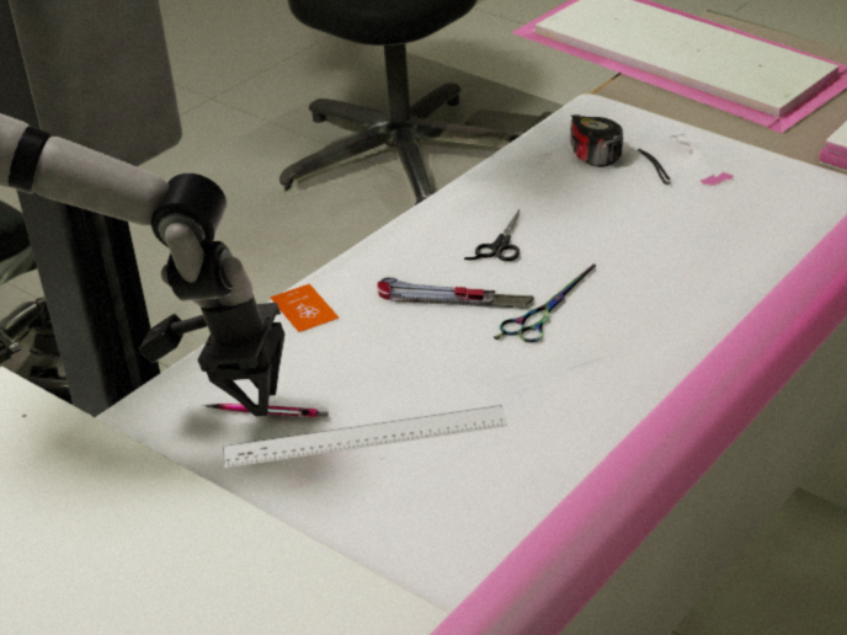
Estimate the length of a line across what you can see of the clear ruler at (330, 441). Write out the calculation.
Real size: about 30.9 cm
Opposite edges: (224, 457), (504, 415)
Size in pixels = sqrt((504 - 224)^2 + (457 - 415)^2) = 283 px
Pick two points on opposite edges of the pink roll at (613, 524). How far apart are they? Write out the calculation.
Real size: about 8.5 cm
Opposite edges: (575, 486), (637, 548)
Size in pixels = sqrt((637 - 575)^2 + (548 - 486)^2) = 88 px
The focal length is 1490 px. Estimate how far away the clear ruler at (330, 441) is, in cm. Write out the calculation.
Depth = focal length * real size / size in pixels = 1490 * 30.9 / 283 = 162.7 cm
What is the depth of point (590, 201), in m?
2.021
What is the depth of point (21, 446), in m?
1.607
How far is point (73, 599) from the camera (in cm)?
142.8
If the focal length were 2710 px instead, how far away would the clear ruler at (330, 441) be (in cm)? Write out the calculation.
Depth = focal length * real size / size in pixels = 2710 * 30.9 / 283 = 295.9 cm
